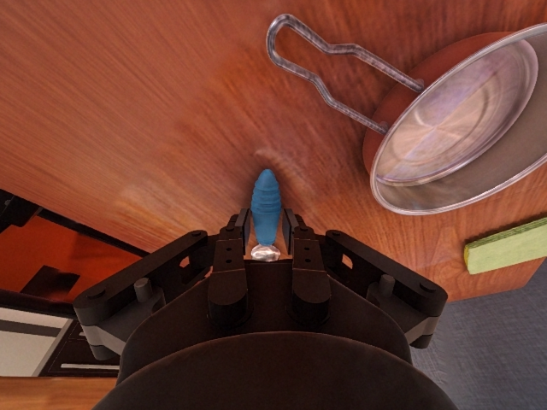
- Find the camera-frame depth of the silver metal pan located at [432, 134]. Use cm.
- 12.2 cm
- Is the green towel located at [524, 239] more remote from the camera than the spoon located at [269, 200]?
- yes
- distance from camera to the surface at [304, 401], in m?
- 0.020 m
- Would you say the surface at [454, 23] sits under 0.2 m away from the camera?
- yes
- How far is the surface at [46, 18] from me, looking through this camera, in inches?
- 3.1 in
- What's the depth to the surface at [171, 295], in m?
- 0.089 m
